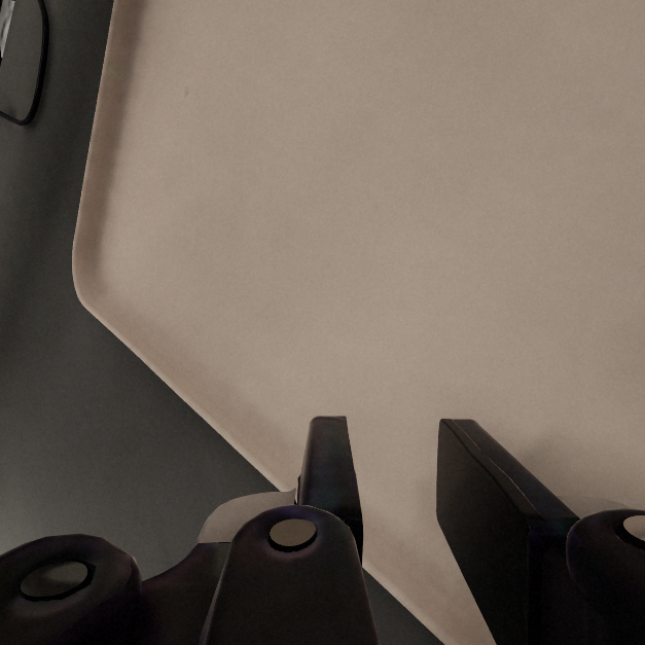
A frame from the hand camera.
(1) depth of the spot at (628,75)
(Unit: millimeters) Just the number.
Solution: 102
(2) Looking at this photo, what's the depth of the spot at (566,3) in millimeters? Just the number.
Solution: 110
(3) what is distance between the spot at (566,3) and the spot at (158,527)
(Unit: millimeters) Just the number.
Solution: 290
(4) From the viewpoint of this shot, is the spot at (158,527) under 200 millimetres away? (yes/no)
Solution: no
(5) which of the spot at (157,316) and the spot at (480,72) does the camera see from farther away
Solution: spot at (157,316)
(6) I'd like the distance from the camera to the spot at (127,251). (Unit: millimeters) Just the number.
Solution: 252
